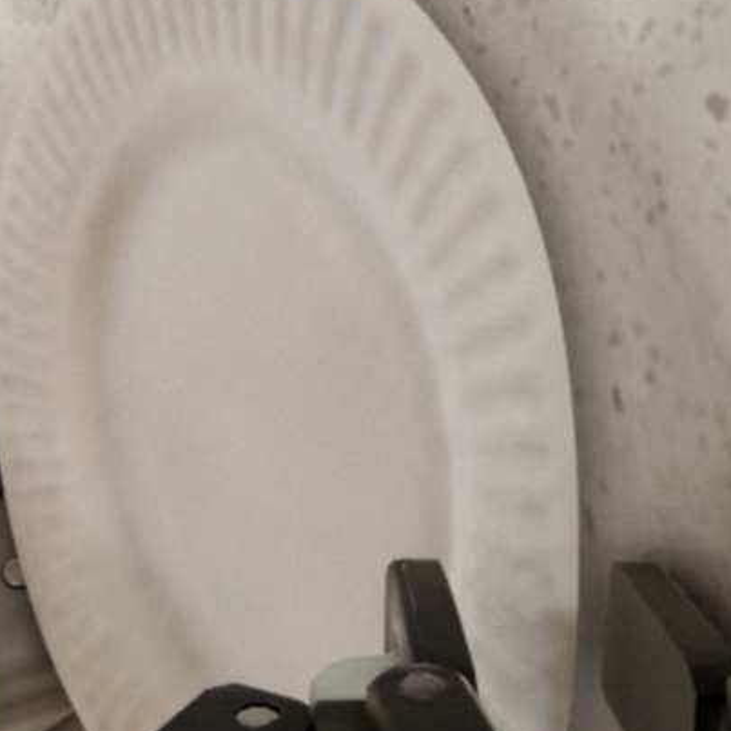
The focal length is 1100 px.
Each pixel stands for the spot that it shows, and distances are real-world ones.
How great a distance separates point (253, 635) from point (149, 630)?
0.166 feet

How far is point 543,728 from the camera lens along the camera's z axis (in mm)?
161

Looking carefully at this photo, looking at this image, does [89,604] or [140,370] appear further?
[89,604]

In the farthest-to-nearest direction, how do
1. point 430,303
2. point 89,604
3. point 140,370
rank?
point 89,604 > point 140,370 > point 430,303

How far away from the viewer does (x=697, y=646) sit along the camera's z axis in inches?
5.32

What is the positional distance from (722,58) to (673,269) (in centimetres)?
2.7

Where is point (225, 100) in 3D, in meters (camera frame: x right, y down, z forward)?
(-0.029, -0.054, 0.228)

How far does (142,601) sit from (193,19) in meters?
0.15

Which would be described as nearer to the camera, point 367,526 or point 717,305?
point 717,305

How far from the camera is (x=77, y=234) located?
286 millimetres

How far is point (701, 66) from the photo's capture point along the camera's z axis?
147mm

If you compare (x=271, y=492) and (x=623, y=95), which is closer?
(x=623, y=95)

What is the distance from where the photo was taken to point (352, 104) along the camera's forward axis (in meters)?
0.19

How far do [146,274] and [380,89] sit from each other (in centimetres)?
11.1

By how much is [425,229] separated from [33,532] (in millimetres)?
192

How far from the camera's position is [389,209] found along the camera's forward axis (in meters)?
0.19

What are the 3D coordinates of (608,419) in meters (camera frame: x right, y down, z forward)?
(0.036, 0.008, 0.166)

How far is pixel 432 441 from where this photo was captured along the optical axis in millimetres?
196

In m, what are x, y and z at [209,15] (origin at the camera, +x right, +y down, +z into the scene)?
(-0.030, -0.068, 0.218)

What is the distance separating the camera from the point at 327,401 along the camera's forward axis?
0.718 ft

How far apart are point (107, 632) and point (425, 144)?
0.604 ft

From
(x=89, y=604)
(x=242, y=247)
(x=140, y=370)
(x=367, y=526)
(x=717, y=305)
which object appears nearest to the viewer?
(x=717, y=305)

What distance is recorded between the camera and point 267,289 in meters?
0.23
